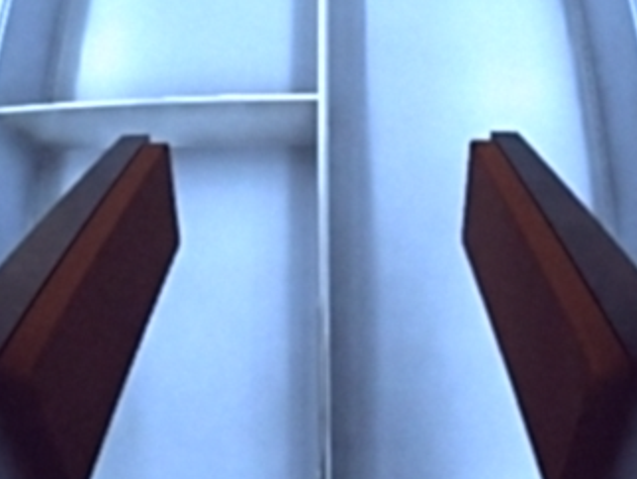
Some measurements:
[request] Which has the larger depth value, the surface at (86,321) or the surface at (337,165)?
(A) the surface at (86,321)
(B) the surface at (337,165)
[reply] B
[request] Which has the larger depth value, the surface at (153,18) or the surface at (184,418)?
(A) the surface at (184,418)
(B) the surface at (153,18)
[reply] B
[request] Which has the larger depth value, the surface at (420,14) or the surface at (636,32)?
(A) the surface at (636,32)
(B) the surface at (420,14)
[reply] B
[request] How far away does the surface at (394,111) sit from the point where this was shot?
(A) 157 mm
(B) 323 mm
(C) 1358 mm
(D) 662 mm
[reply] A
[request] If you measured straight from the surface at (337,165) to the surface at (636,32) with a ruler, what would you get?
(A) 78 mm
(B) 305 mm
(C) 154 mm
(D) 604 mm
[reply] A
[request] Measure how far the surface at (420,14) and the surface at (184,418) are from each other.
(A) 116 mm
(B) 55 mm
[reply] A
